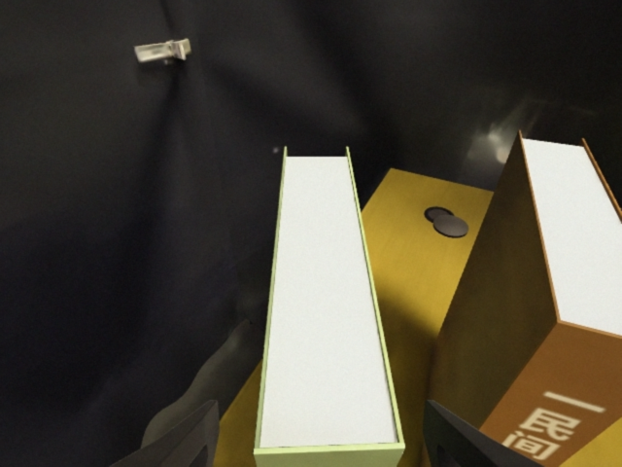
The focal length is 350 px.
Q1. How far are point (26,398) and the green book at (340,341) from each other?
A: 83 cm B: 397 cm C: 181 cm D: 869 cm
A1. A: 83 cm

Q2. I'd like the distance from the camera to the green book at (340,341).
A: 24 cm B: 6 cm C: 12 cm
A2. C: 12 cm

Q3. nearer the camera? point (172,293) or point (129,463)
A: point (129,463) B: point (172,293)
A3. A: point (129,463)

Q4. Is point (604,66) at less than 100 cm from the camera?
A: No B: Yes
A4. B: Yes

